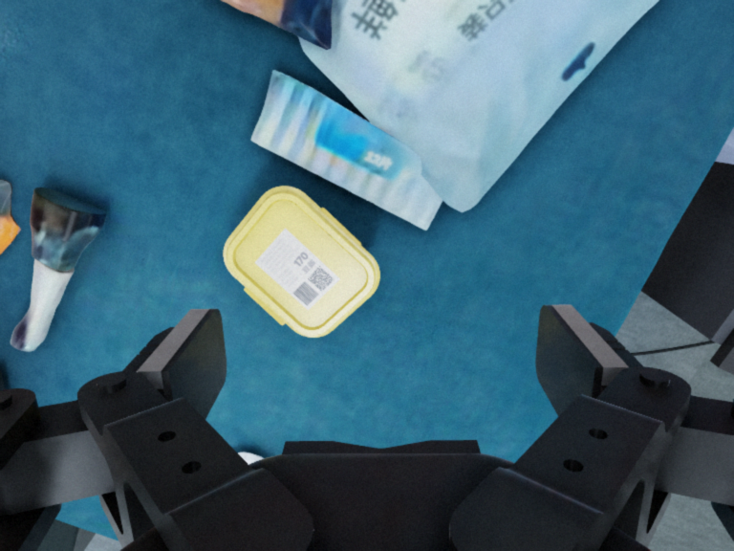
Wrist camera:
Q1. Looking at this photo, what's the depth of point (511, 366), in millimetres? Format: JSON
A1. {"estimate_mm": 437}

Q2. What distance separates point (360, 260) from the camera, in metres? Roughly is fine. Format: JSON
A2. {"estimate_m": 0.35}

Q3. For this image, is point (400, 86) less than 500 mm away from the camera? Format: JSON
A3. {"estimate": true}

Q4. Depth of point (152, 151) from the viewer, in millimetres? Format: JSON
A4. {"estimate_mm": 396}

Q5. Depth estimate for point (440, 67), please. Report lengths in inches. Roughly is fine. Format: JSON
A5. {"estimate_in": 14}

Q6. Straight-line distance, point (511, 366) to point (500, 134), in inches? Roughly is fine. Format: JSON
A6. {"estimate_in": 7}

